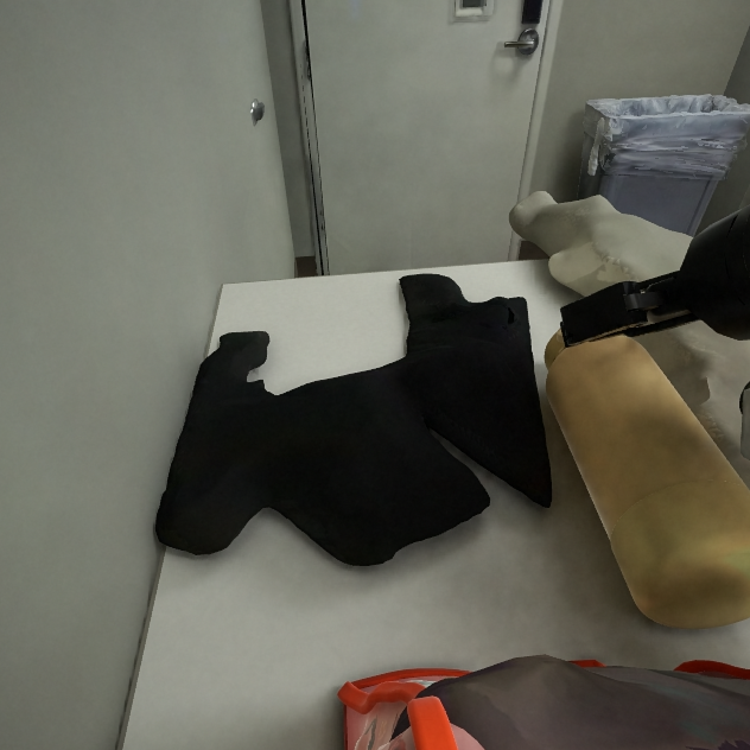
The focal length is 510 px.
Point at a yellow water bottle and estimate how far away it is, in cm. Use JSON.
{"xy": [679, 507], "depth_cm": 30.3}
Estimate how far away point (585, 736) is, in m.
0.140
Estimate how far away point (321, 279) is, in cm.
70.0
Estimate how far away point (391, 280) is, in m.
0.692
